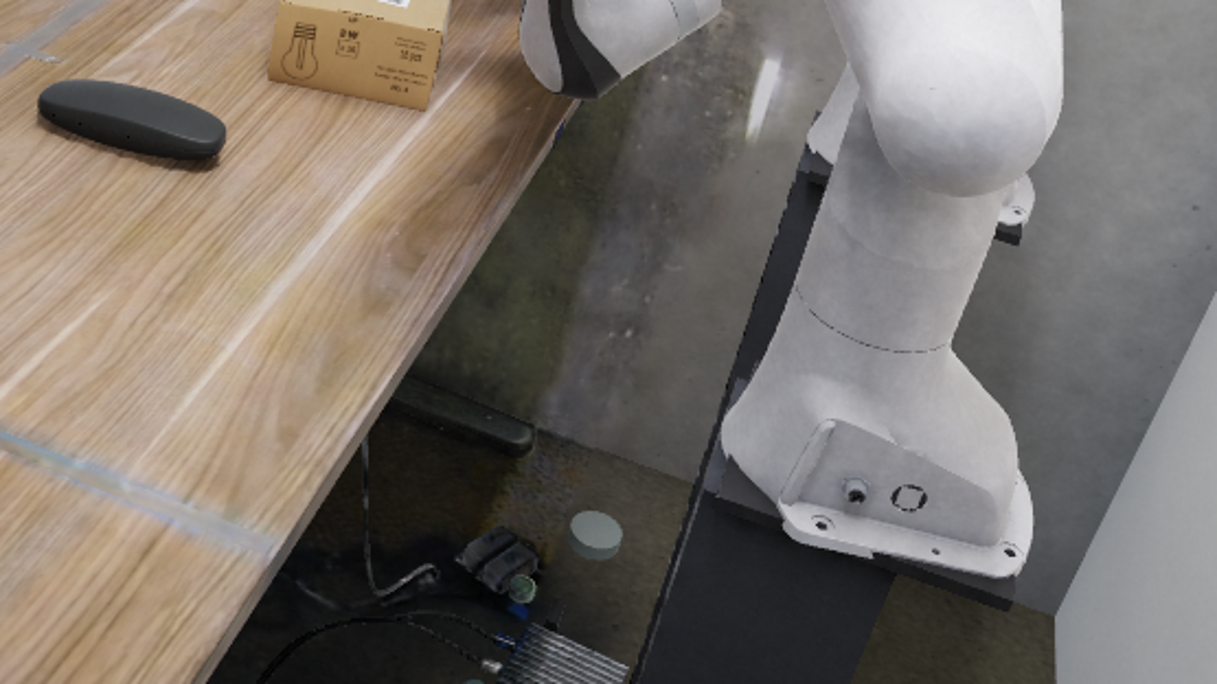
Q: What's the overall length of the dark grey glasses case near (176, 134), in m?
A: 0.16 metres.
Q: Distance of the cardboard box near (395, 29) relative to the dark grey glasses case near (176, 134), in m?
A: 0.24 metres.
